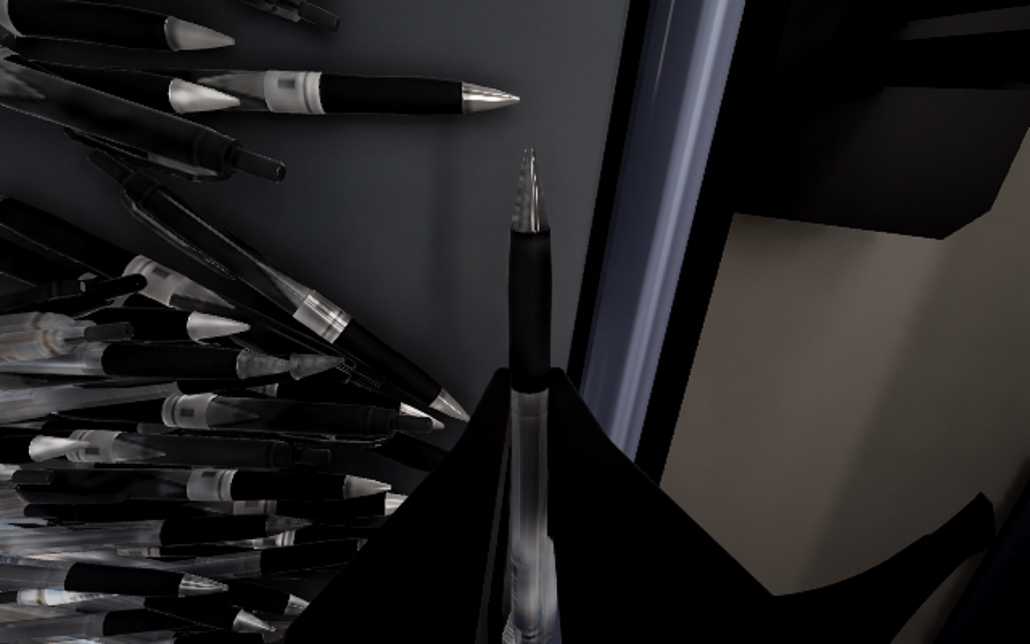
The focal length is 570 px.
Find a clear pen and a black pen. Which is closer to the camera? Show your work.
Clear pen: pixel (63, 536), depth ≈ 19.4 cm
Black pen: pixel (206, 153), depth ≈ 13.0 cm
Comparison: 13.0 < 19.4
Closer: black pen
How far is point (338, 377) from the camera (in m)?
0.19
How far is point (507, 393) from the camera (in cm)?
11.0
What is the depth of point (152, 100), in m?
0.14
